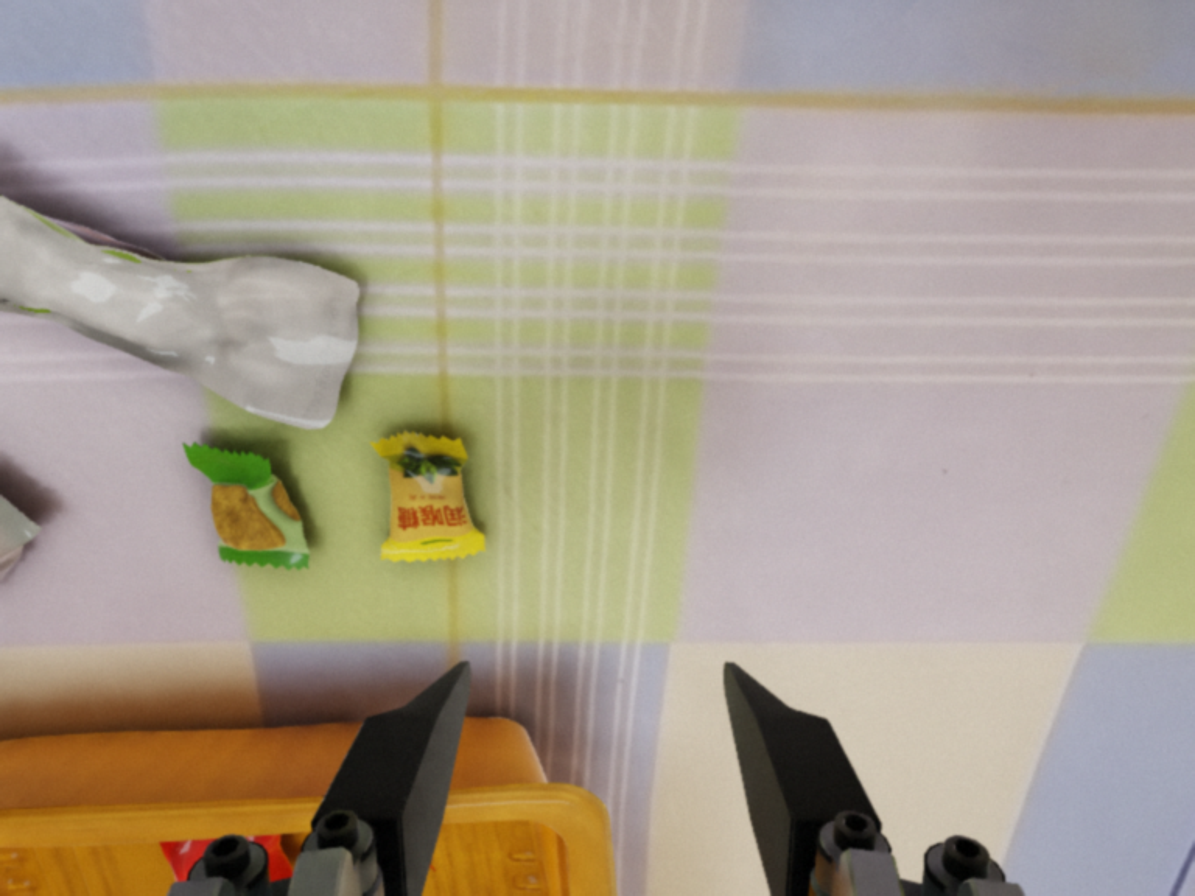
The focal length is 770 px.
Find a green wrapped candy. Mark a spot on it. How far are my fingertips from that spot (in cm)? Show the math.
Where the fingertips would meet: pixel (596, 663), depth ≈ 16.8 cm
Green wrapped candy: pixel (260, 520), depth ≈ 21.7 cm
Ahead = object depth - fingertip depth = 21.7 - 16.8 = 4.9 cm
Right of the fingertips ≈ -9.5 cm
Down from the fingertips ≈ -2.7 cm
Distance = sqrt(ahead^2 + right^2 + down^2) = sqrt(4.9^2 + (-9.5)^2 + (-2.7)^2) = 11.0 cm
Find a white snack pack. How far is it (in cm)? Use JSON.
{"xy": [150, 302], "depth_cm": 18.7}
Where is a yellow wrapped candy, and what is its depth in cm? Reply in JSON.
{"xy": [445, 523], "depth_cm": 22.6}
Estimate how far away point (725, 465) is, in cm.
23.0
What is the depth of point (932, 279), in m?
0.207
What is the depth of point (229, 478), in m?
0.217
